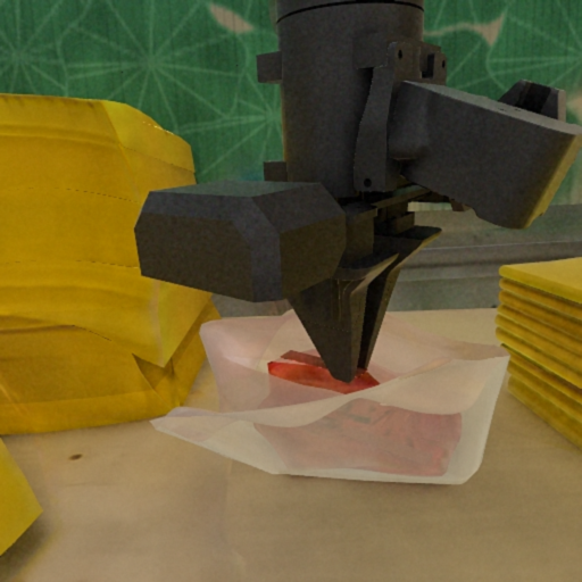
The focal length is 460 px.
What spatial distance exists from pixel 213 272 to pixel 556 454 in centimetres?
21.9

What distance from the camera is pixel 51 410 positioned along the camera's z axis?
0.29m

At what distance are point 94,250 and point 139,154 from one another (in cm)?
7.1

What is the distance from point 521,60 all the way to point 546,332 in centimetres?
40.9

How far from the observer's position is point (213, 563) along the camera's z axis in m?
0.18

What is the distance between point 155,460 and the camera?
0.833 ft

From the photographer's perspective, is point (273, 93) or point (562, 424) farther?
point (273, 93)

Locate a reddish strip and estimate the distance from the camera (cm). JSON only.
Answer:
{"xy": [296, 357], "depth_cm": 24.9}

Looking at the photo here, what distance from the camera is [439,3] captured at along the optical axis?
1.692 ft

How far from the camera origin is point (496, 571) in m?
0.17

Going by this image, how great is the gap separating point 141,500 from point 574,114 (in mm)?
604

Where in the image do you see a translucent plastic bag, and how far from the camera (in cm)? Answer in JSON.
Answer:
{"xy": [391, 442], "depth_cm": 19.4}

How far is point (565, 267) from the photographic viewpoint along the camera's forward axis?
289 millimetres

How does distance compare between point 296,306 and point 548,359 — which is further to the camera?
point 548,359

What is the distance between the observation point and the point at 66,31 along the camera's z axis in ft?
1.67

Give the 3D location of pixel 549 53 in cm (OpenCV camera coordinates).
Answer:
(29.8, -27.3, 52.9)

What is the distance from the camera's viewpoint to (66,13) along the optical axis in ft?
1.66

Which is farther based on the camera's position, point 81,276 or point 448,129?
point 81,276

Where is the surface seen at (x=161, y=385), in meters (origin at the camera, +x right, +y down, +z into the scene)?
(-0.089, 0.065, 0.315)
